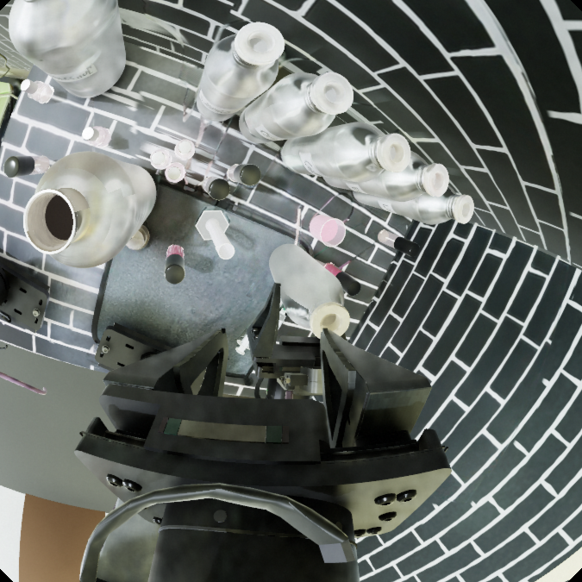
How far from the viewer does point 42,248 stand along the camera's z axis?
116 millimetres

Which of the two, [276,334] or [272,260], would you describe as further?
[272,260]

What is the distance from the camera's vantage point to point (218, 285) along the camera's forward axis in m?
0.424

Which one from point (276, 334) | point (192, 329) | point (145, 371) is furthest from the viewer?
point (192, 329)

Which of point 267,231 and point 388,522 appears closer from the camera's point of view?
point 388,522

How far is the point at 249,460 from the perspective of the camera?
55 mm

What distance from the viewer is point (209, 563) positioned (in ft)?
0.115

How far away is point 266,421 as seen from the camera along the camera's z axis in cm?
6.5

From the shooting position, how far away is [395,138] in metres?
0.195

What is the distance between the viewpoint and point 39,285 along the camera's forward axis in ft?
0.932

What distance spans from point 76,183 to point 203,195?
0.234 metres

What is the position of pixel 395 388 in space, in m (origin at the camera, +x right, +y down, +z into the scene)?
(0.030, 0.028, 0.074)

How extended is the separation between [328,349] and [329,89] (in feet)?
0.626

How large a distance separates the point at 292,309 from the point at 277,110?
0.182 meters

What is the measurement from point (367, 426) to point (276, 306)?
0.729 ft

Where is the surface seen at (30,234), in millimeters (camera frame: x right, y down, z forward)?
(-154, -33, 110)

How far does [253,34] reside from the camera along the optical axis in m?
0.130
